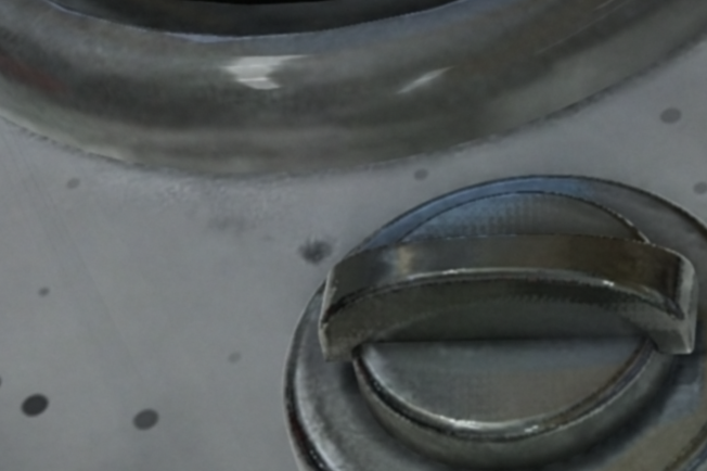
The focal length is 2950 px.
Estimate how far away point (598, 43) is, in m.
0.346
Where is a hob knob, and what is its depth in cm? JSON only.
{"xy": [442, 344], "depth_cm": 31.4}
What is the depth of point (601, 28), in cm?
34.6
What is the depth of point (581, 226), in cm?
32.1
